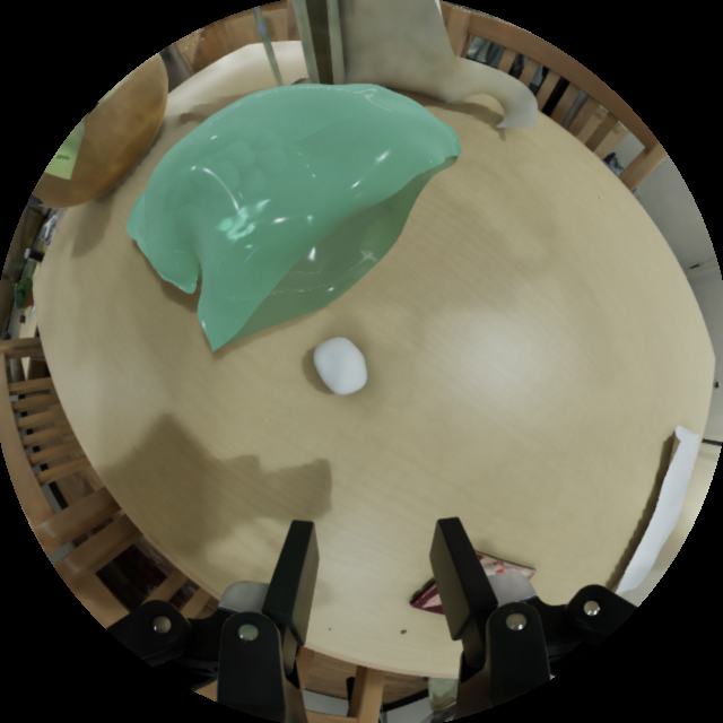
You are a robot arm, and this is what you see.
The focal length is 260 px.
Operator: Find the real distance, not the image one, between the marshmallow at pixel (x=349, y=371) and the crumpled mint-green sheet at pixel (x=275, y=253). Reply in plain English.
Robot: A string stretched from the marshmallow at pixel (x=349, y=371) to the crumpled mint-green sheet at pixel (x=275, y=253) would measure 71 mm.
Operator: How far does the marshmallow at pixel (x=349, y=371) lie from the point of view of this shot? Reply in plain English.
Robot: The z-distance from the camera to the marshmallow at pixel (x=349, y=371) is 133 mm.
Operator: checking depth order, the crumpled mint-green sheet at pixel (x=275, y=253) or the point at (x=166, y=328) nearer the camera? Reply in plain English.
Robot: Between the crumpled mint-green sheet at pixel (x=275, y=253) and the point at (x=166, y=328), the one closer to the camera is the crumpled mint-green sheet at pixel (x=275, y=253).
